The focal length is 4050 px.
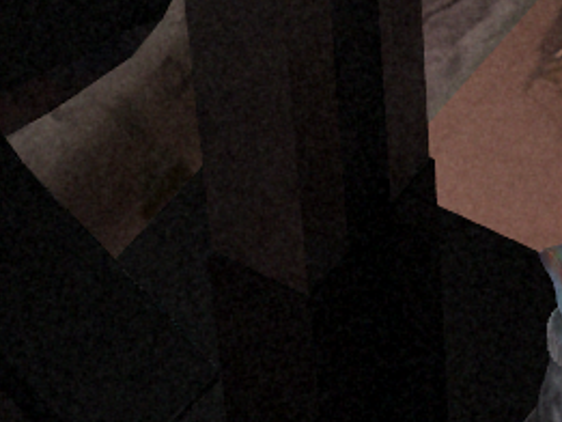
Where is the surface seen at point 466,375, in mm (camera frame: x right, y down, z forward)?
(136, 121, 2972)

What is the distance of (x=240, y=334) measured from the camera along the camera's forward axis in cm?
264.2

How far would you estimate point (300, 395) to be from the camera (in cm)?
264.6

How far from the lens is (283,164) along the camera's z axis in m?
2.486

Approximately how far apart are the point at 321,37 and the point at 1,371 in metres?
0.727

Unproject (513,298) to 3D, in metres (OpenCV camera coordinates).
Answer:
(0.173, 0.065, 3.020)

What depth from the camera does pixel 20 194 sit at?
1780 mm

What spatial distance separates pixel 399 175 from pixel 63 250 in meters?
0.852

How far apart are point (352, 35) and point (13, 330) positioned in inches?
31.63

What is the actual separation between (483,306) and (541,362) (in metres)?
0.070

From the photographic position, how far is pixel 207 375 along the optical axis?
1.780 meters

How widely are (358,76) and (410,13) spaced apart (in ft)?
0.174

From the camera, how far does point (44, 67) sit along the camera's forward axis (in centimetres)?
183.5

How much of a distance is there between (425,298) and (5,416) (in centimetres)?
98.3

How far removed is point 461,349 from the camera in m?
2.989

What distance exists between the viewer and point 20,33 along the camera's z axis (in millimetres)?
1838

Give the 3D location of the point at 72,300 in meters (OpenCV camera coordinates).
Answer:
(-0.091, 0.039, 1.769)

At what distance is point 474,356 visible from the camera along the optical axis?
2984 millimetres
